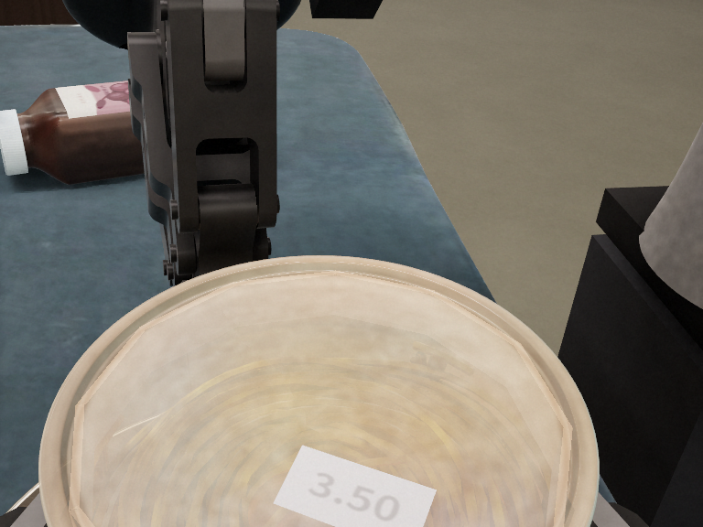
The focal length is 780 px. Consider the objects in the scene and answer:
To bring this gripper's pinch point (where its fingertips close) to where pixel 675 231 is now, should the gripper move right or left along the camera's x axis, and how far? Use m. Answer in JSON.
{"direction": "right", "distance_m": 0.182}

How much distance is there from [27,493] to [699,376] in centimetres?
33.5

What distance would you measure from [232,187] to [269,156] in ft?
0.04

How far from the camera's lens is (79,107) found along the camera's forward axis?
0.49m

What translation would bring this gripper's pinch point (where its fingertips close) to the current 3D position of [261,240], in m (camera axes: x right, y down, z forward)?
(-0.018, -0.055, 0.061)

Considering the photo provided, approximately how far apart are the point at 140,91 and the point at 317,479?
5.48 inches

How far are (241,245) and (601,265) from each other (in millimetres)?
345

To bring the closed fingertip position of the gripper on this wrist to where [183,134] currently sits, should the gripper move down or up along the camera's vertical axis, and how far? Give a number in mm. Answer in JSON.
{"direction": "up", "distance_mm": 78}

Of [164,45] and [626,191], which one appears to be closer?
[164,45]

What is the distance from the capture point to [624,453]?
47.8 cm

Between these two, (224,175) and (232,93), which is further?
(224,175)

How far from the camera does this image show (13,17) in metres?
1.30

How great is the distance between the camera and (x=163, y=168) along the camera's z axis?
208 millimetres

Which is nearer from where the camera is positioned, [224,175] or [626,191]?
[224,175]

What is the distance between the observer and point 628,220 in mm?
478

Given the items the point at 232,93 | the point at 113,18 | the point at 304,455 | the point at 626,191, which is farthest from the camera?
the point at 626,191

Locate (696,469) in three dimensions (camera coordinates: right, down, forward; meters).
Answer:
(0.189, 0.113, 0.430)

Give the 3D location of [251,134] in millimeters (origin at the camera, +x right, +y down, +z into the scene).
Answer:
(-24, -31, 187)

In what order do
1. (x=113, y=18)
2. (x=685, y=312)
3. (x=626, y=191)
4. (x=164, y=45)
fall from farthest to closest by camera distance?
(x=626, y=191) → (x=685, y=312) → (x=113, y=18) → (x=164, y=45)

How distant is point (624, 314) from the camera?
470 mm

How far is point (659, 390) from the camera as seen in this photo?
438 mm

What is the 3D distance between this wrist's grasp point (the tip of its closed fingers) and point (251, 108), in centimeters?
9.4

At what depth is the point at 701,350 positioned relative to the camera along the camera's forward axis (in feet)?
1.36

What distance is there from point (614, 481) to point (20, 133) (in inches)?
16.85

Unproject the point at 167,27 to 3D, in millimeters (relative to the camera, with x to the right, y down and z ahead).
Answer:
(-43, -54, 181)

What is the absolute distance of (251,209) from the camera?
19.5 cm

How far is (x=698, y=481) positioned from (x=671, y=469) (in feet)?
0.07
